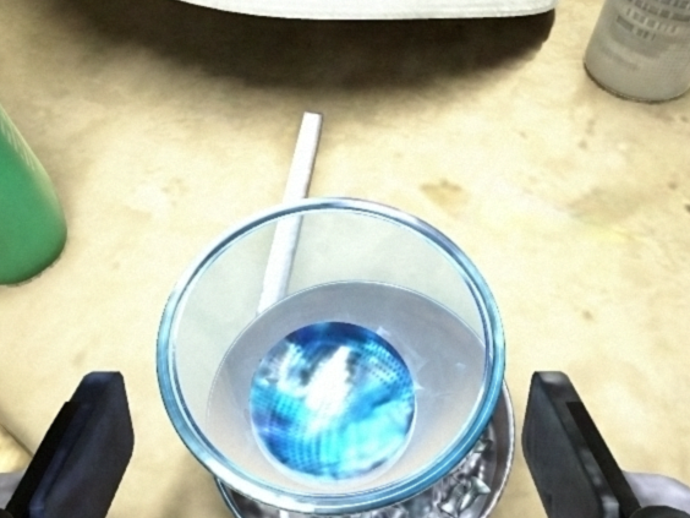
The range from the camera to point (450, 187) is 26.1 cm.
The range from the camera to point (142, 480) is 19.4 cm.
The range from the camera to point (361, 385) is 18.7 cm.
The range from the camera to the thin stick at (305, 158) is 26.1 cm.
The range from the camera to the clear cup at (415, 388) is 17.9 cm.
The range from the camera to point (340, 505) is 12.3 cm.
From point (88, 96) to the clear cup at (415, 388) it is 21.6 cm.
